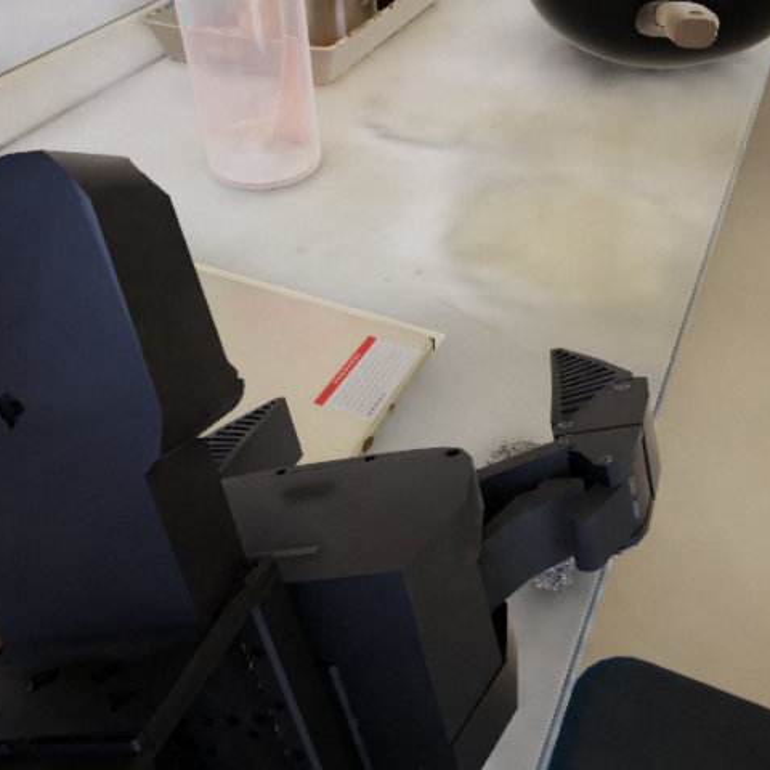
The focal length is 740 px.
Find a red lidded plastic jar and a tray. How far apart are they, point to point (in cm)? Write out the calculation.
Red lidded plastic jar: at (254, 103), depth ≈ 58.1 cm
Tray: at (321, 68), depth ≈ 75.9 cm
Difference across the image ≈ 11.0 cm
Depth difference = 75.9 - 58.1 = 17.8 cm
Straight-line distance = √(difference across the image² + depth difference²) = √(11.0² + 17.8²) = 20.9 cm
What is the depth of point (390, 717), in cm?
14.6
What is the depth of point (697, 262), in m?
0.55
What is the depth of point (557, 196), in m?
0.62
